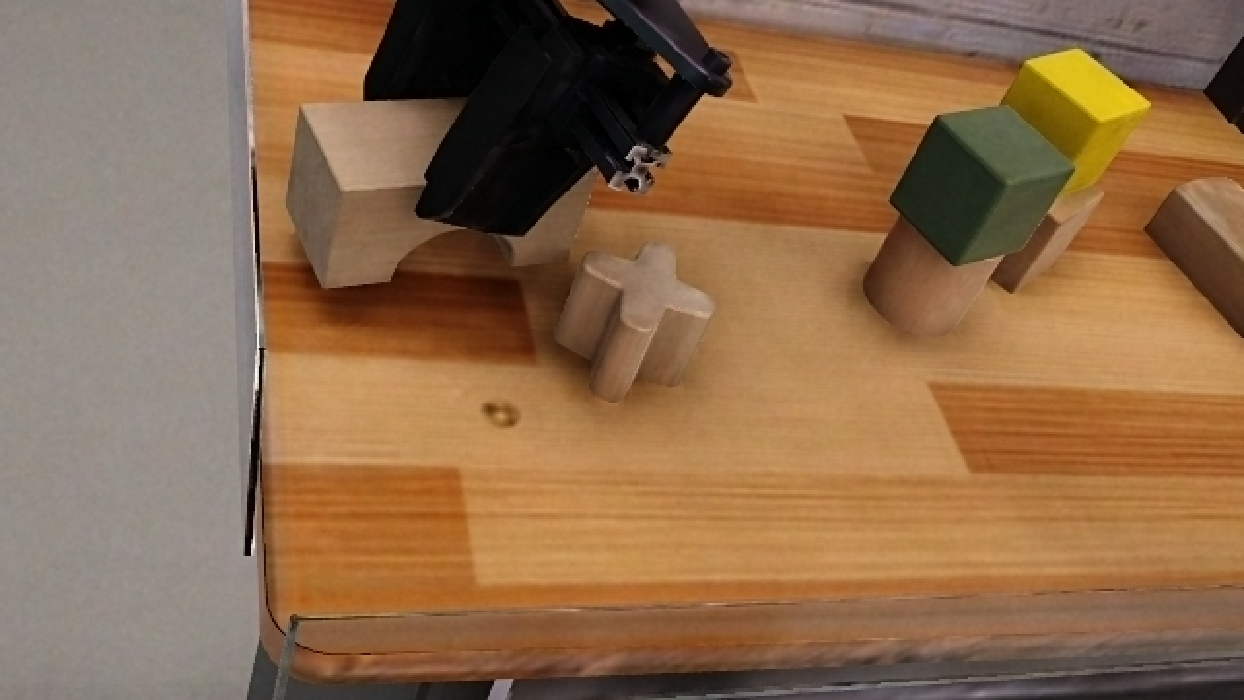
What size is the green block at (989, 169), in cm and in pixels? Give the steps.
Actual size ≈ 3.8 cm
Edge pixels: (927, 240), (1029, 125)
Apparent size = √((1029 − 927)² + (240 − 125)²) = 154 px
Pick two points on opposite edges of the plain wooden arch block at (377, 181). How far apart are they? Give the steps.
Actual size ≈ 3.9 cm
Edge pixels: (377, 101), (377, 281)
Apparent size = 281 − 101 = 180 px
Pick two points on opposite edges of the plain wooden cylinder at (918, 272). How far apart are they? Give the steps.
Actual size ≈ 2.8 cm
Edge pixels: (878, 249), (971, 303)
Apparent size = √((971 − 878)² + (303 − 249)²) = 108 px
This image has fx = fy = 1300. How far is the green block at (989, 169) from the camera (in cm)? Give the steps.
Distance from the camera = focal length × actual size ÷ apparent size = 1300 × 3.8 ÷ 154 = 32.1 cm
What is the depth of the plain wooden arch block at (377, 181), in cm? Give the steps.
Distance from the camera = focal length × actual size ÷ apparent size = 1300 × 3.9 ÷ 180 = 28.2 cm
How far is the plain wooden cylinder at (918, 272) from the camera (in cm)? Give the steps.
Distance from the camera = focal length × actual size ÷ apparent size = 1300 × 2.8 ÷ 108 = 33.7 cm
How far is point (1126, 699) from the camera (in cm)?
36.4
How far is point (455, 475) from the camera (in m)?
0.267
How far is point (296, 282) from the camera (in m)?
0.292
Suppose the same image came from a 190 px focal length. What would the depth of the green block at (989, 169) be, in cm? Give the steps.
Distance from the camera = focal length × actual size ÷ apparent size = 190 × 3.8 ÷ 154 = 4.7 cm
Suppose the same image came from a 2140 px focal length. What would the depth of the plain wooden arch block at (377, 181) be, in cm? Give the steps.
Distance from the camera = focal length × actual size ÷ apparent size = 2140 × 3.9 ÷ 180 = 46.4 cm
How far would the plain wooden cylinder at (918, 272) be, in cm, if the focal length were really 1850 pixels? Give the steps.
Distance from the camera = focal length × actual size ÷ apparent size = 1850 × 2.8 ÷ 108 = 48.0 cm
